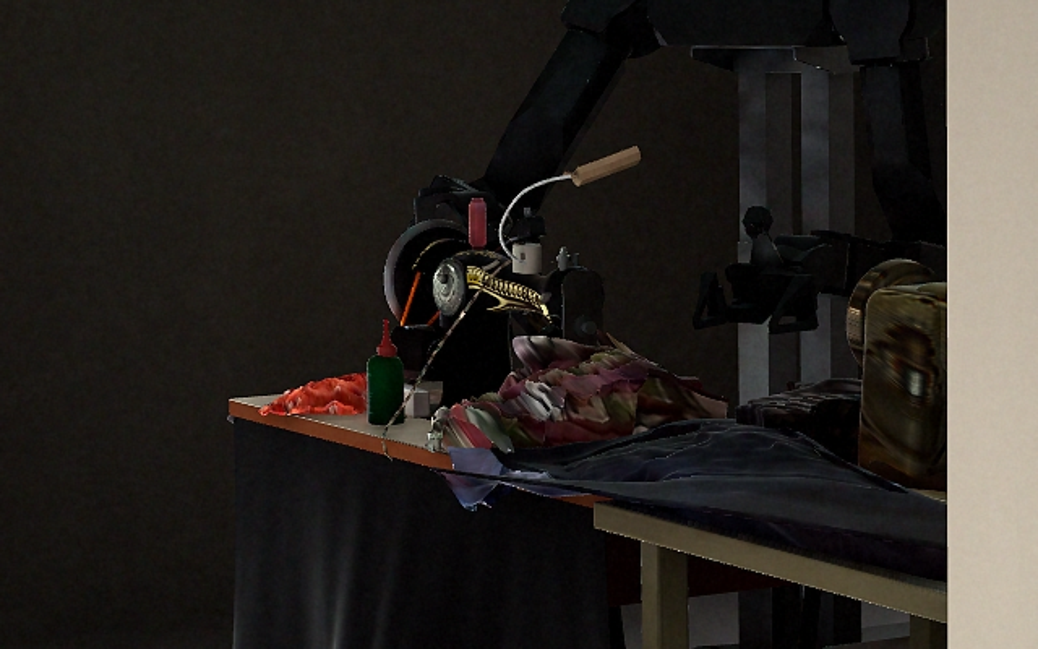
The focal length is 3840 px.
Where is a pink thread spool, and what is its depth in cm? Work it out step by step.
Pixel: (479, 239)
Edge pixels: (477, 197), (477, 249)
Span in the image = 249 - 197 = 52 px
Real span ≈ 5.9 cm
Distance = focal length * real span / span in the image = 3840 * 5.9 / 52 = 435.7 cm
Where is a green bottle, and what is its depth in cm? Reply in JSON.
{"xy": [380, 401], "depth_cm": 430.2}
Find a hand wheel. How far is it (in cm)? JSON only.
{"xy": [401, 255], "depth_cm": 446.2}
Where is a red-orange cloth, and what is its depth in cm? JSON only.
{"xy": [338, 396], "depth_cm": 441.9}
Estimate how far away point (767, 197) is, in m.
5.09
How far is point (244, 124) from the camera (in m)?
6.29
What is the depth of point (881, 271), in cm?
373.9
